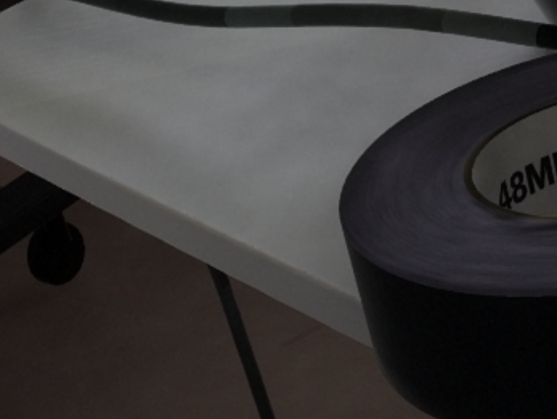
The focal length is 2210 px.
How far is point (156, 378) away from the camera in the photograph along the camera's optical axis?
7.308 ft

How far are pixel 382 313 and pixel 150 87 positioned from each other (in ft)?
0.961

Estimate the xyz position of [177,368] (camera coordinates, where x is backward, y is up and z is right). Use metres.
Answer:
(-2.235, -0.161, -0.102)

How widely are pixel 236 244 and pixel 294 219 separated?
0.022 metres

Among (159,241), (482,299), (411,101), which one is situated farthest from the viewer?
(159,241)

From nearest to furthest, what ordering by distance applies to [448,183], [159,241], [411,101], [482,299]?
[482,299], [448,183], [411,101], [159,241]

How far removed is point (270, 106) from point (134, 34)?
0.411ft

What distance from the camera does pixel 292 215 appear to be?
2.441 ft

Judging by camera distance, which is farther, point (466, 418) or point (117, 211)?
point (117, 211)

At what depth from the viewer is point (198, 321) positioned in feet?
7.587

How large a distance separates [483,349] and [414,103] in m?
0.237

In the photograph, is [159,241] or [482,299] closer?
[482,299]

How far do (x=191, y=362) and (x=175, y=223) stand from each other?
1.476 m

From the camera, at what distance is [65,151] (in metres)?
0.841

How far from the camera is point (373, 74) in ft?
2.741

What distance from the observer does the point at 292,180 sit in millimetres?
769

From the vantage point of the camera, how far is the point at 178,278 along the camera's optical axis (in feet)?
7.915

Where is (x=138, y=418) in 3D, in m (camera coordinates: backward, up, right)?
(-2.165, -0.204, -0.137)

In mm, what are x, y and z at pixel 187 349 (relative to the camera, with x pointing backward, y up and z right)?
(-2266, -143, -94)

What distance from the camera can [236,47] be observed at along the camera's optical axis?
895 mm

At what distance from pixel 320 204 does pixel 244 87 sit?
4.74 inches

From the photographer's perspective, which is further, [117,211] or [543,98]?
[117,211]

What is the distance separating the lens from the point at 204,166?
2.618 ft
